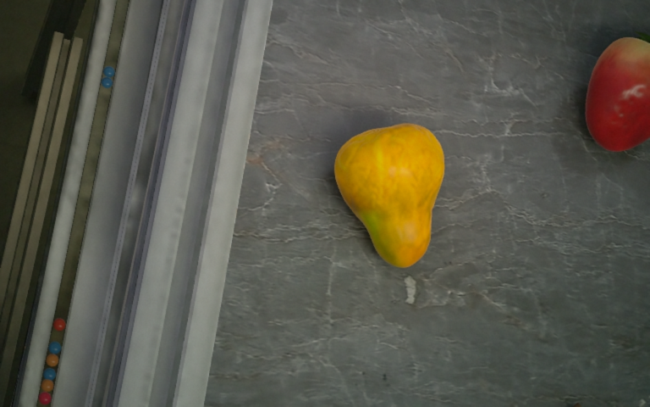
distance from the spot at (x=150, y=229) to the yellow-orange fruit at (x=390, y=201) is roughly 0.452 m
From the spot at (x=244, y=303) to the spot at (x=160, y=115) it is 0.133 m.
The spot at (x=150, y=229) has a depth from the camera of 0.678 m.
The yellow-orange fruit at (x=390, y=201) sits 1.118 m from the camera.
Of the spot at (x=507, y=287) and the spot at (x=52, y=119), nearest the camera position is the spot at (x=507, y=287).
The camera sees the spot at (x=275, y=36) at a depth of 1.194 m.
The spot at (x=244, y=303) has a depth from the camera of 1.112 m.
